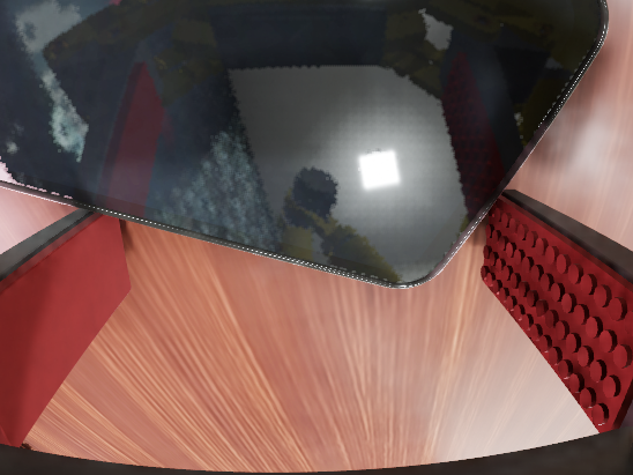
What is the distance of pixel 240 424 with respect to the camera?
18.1 cm

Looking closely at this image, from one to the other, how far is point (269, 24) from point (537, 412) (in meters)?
0.212

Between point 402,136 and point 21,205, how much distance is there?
9.5 centimetres

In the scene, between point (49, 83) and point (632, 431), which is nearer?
point (632, 431)

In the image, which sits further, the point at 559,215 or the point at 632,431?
the point at 559,215

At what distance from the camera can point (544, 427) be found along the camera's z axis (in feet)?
0.677

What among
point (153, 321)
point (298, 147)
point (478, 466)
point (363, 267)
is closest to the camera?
point (478, 466)

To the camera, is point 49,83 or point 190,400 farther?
point 190,400

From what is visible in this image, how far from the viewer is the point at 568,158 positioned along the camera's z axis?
0.092 meters

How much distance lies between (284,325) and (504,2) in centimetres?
10.4

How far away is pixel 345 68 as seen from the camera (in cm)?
6.8

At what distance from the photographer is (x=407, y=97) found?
71 mm

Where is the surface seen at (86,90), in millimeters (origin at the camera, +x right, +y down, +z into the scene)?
(-41, -26, 67)

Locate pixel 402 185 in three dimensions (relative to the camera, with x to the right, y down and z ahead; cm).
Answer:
(1.7, -1.0, 8.4)

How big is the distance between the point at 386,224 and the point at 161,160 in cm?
4.7

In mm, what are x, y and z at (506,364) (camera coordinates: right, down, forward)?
(74, 49, 154)

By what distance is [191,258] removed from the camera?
111 millimetres

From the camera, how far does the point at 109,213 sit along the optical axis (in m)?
0.085

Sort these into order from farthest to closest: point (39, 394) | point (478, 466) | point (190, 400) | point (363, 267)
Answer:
point (190, 400), point (363, 267), point (39, 394), point (478, 466)

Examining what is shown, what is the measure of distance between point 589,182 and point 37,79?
12.5 cm

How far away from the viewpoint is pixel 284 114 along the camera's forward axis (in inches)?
2.88

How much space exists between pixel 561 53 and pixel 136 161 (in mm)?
81

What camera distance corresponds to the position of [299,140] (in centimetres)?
7.7
